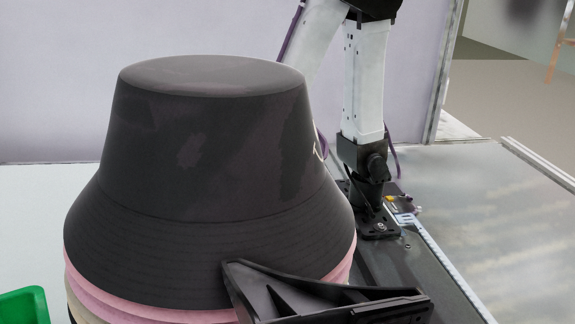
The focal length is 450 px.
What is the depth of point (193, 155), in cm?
28.5
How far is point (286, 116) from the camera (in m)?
0.308
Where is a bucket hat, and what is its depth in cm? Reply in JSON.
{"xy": [151, 220], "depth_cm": 29.5}
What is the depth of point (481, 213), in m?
0.844
